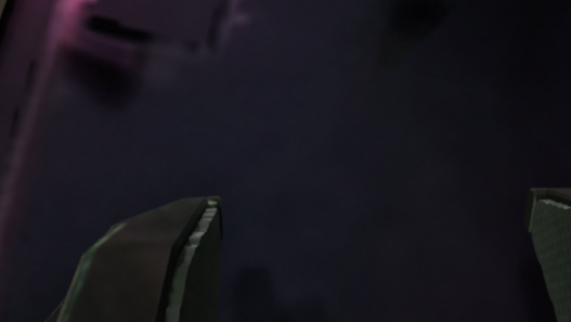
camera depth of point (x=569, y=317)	7.3 cm
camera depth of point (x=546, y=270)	7.9 cm
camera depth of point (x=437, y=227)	10.5 cm
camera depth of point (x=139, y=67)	10.6 cm
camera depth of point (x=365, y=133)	10.6 cm
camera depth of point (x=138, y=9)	10.7 cm
